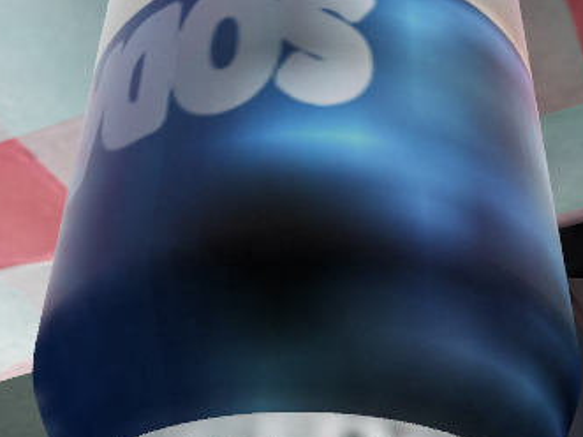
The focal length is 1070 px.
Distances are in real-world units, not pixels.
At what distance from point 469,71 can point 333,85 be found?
0.020 metres

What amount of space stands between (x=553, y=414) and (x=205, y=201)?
44mm

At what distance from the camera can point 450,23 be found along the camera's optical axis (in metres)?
0.131

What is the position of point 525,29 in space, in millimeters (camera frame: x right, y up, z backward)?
(47, 38, -213)

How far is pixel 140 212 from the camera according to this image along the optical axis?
0.374 ft

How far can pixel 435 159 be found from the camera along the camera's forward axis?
11.5 cm

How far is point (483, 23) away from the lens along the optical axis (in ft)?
0.448

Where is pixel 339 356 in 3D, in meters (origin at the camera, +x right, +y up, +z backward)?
(0.005, -0.013, -0.103)

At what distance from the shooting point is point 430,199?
111 millimetres

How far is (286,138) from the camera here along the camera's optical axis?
0.113 metres

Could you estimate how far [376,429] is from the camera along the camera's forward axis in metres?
0.100

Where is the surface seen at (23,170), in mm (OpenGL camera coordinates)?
(-62, 11, -250)

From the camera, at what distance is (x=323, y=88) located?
4.63 inches

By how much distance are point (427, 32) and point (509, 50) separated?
18mm

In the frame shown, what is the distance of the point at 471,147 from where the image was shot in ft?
0.391
